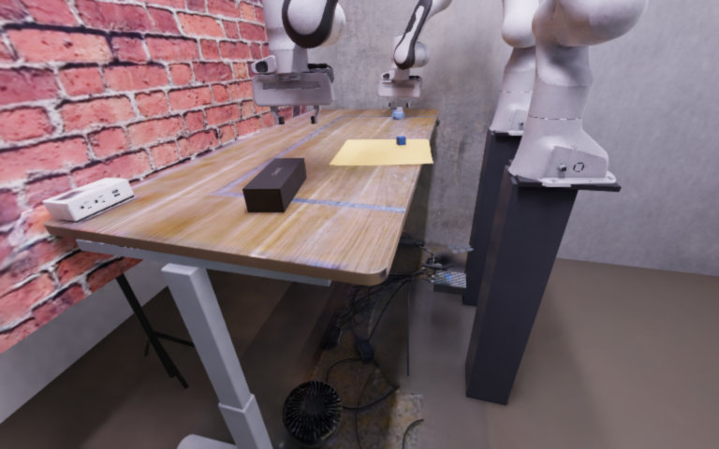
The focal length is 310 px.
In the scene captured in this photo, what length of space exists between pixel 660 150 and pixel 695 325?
83.9 cm

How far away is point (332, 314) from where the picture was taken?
1.555 meters

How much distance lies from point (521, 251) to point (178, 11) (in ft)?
4.039

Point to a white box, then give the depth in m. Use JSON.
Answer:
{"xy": [88, 202], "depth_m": 0.656}

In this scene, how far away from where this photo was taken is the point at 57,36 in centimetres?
65.5

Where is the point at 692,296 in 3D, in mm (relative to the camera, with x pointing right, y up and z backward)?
(1711, -368, -1568)

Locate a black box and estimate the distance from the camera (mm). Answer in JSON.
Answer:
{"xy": [266, 193], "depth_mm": 622}

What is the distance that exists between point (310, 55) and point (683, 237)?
228.7 cm

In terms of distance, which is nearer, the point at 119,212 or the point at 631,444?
the point at 119,212

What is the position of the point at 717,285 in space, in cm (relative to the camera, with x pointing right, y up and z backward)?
(190.9, -32.7, -162.6)

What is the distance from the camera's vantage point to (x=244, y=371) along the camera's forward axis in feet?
4.237

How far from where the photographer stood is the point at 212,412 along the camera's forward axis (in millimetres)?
1149

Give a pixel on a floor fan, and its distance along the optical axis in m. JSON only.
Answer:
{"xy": [320, 419], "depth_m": 1.030}

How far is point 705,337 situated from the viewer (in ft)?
4.428

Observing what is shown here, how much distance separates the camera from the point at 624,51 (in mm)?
1373

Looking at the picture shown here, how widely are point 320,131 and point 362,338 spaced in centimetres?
95.5

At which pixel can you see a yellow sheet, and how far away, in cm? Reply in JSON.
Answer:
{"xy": [377, 154], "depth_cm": 97.9}

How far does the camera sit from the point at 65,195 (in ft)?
2.139

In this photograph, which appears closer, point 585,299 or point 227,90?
point 227,90

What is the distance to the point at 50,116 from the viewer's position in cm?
65.4

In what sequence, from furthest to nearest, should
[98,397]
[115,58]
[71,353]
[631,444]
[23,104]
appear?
[71,353]
[98,397]
[631,444]
[115,58]
[23,104]
